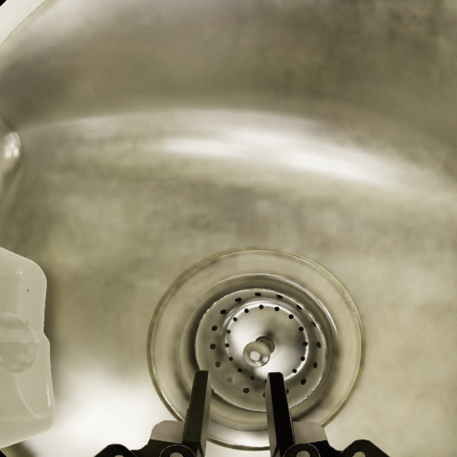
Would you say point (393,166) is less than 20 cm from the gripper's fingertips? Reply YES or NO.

YES.

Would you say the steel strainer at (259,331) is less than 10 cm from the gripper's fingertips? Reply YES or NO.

YES.

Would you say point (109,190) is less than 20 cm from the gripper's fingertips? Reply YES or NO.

YES.

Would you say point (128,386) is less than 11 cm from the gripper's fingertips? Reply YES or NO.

YES.

